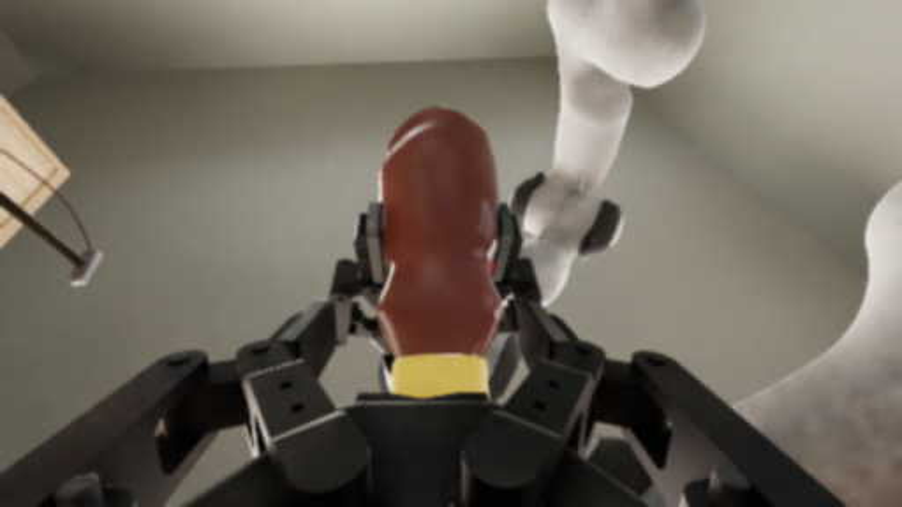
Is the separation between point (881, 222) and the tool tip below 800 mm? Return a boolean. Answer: true
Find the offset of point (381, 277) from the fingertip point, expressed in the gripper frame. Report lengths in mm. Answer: left by 24 mm; up by 11 mm; forward by 28 mm
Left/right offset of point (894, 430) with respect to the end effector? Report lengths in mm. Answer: right by 283 mm
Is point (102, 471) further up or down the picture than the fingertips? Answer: down
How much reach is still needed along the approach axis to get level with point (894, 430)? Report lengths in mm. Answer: 33 mm
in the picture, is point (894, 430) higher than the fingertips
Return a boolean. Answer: false
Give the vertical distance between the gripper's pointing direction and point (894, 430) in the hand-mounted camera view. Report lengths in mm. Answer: down by 93 mm
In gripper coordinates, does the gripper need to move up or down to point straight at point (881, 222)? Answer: up
